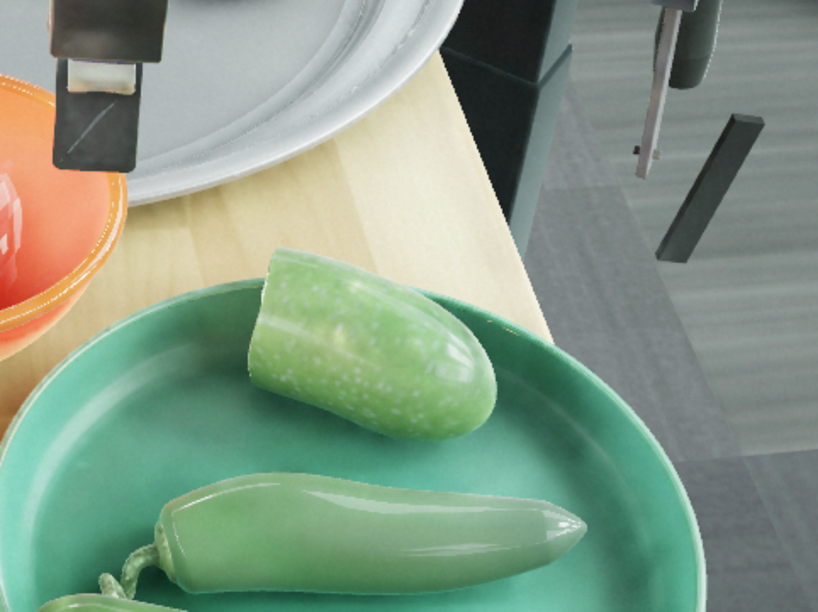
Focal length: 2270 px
Q: Give the depth of the small green chilli pepper at (235, 536) relative to the camera.
[a] 42.5 inches
[b] 11.9 inches
[c] 22.5 inches
A: c
Q: Actual length of the small green chilli pepper at (235, 536), please.
[a] 1.2 inches
[b] 4.4 inches
[c] 2.9 inches
[d] 1.9 inches
A: b
Q: The small green chilli pepper at (235, 536) width?
[a] 2.4 inches
[b] 4.9 inches
[c] 1.1 inches
A: c
